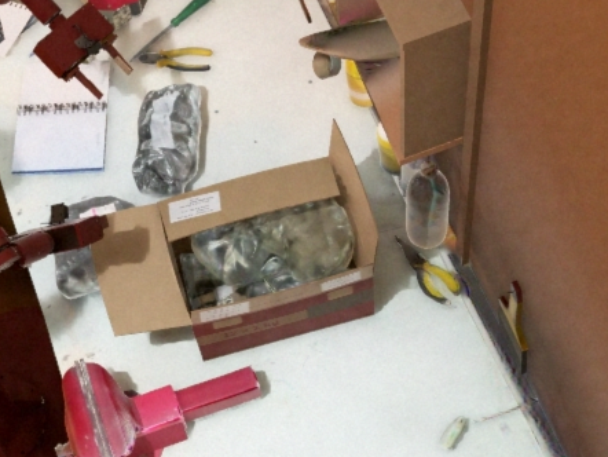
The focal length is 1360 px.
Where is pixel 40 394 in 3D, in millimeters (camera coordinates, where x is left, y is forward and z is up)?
(654, 3358, -411)

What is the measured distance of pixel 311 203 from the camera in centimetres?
262.0

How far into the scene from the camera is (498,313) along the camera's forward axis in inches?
100.36

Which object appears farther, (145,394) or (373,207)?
(373,207)

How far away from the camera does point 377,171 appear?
9.195 feet

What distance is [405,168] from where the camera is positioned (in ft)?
8.757

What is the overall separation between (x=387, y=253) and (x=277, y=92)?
45.3cm

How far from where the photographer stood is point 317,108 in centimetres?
288.5

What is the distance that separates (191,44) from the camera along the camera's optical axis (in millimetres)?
2985

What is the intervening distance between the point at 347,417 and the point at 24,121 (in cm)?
96.0

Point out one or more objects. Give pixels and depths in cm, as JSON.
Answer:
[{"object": "brown cardboard box", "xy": [139, 253], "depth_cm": 254.5}, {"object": "translucent bottle", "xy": [421, 220], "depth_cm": 259.2}]

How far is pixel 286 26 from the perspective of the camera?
9.812ft

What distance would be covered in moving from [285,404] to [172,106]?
0.669 m

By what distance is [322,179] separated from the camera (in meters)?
2.567

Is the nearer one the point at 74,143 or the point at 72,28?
the point at 72,28

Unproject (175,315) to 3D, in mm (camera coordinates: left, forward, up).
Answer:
(236, 2486, -160)

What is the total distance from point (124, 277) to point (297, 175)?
0.382m
